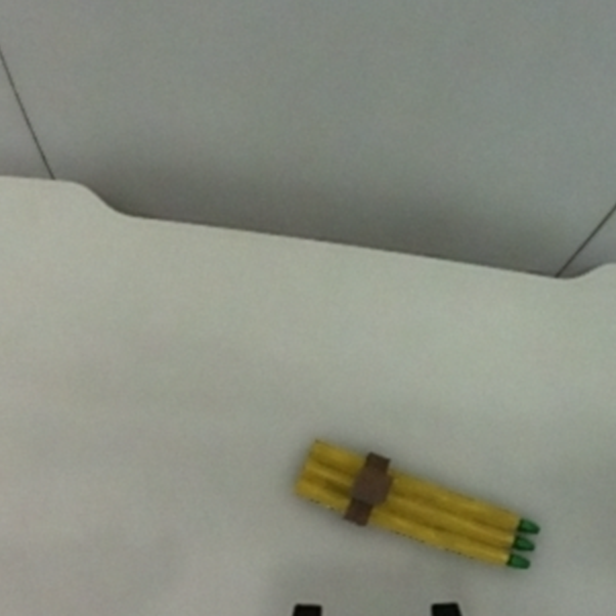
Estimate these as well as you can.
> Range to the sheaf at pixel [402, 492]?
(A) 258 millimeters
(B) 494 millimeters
(A)
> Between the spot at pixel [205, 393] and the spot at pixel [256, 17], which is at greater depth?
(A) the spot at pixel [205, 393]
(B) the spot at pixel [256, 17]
(A)
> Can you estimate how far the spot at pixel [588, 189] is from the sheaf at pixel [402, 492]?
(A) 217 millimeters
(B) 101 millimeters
(A)
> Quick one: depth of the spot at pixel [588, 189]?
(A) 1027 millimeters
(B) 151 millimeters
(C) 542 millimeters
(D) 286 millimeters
(D)
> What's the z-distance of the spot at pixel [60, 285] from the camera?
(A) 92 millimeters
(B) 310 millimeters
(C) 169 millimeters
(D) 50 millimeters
(B)
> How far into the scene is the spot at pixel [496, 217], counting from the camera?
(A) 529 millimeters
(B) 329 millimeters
(B)
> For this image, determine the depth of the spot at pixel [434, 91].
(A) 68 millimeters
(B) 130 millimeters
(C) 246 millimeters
(C)
